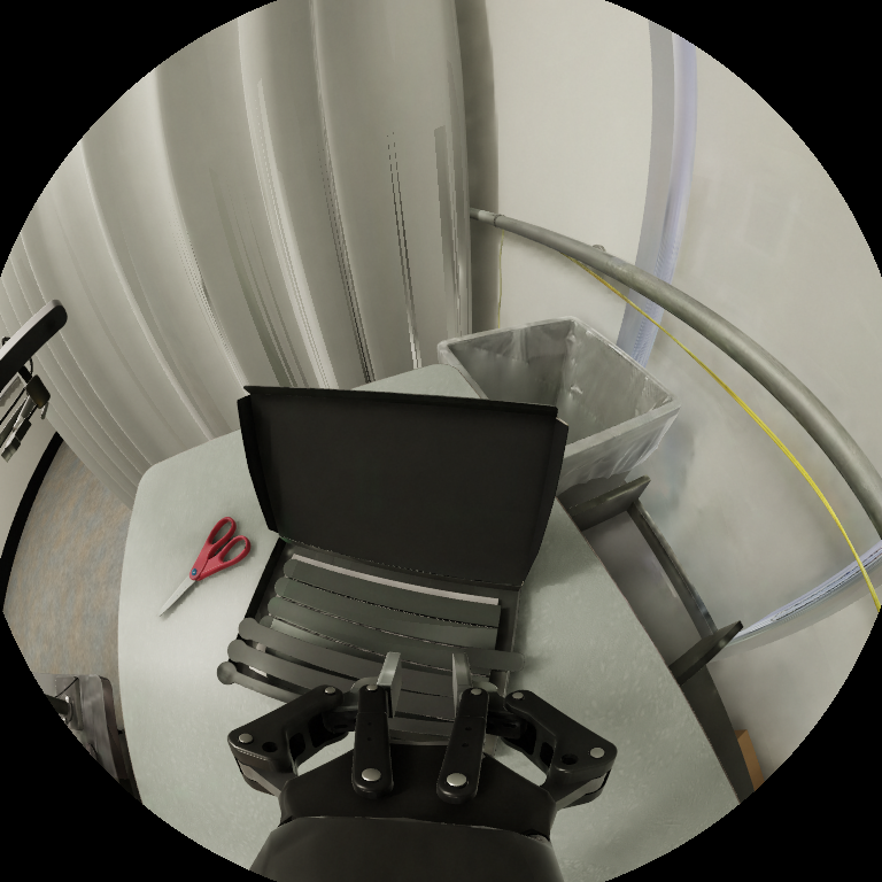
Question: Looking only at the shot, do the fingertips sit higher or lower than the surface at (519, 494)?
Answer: Lower

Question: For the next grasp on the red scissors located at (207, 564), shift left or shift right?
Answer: Left

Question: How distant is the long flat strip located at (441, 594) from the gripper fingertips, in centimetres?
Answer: Around 12.7 centimetres

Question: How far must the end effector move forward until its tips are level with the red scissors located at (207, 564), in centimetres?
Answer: Around 14.2 centimetres

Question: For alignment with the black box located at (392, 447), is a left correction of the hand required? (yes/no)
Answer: Yes

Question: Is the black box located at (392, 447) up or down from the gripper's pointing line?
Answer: Up

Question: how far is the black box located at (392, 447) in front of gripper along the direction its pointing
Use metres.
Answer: Around 0.070 metres

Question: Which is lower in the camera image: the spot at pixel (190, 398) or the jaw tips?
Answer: The jaw tips

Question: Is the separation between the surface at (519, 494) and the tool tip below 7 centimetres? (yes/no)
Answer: No

